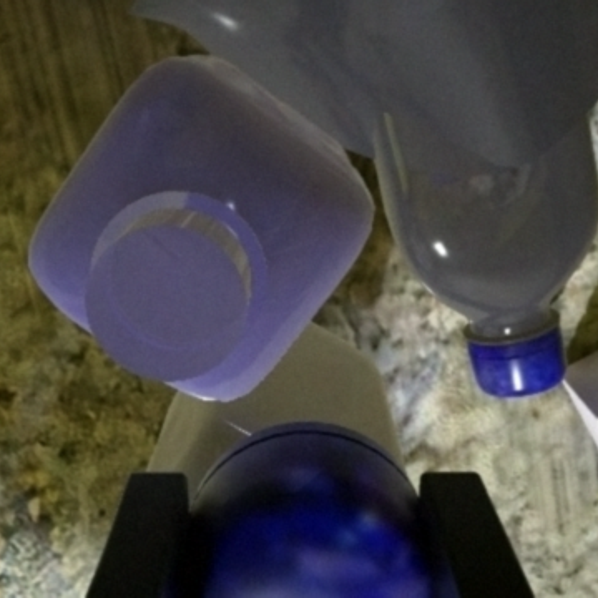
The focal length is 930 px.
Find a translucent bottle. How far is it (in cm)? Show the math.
Pixel: (191, 191)
Edges: (86, 148), (313, 315)
Span in the image = sqrt((313 - 86)^2 + (315 - 148)^2) = 282 px
Physical span ≈ 5.6 cm
Depth = focal length * physical span / span in the image = 930 * 5.6 / 282 = 18.5 cm
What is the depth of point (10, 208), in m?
0.325
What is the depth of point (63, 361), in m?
0.339
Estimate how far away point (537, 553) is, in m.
0.359
